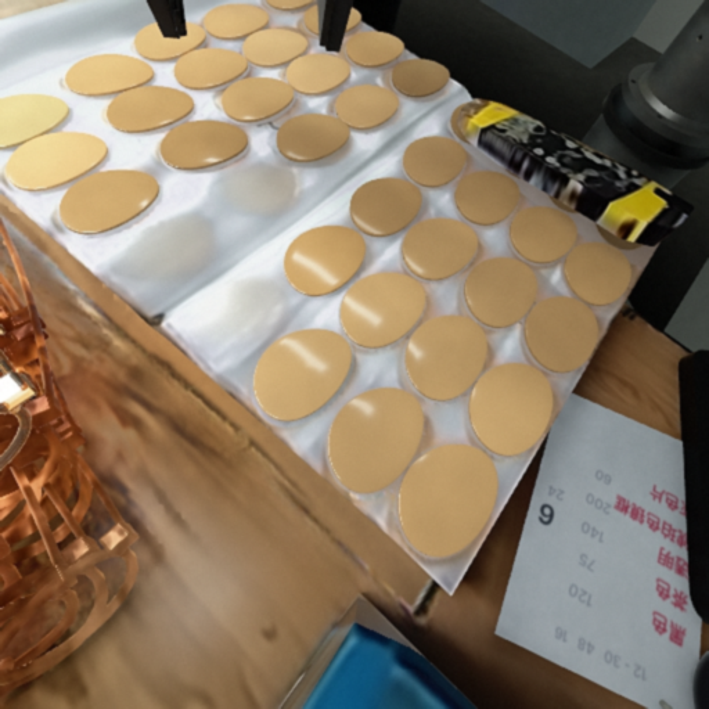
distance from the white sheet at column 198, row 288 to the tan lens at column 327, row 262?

6.6 centimetres

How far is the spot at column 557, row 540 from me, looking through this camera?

20.4 centimetres

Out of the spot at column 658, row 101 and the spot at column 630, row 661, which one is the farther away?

the spot at column 658, row 101

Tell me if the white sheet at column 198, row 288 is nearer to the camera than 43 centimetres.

yes

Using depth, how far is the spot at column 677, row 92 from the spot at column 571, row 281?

37.3 centimetres

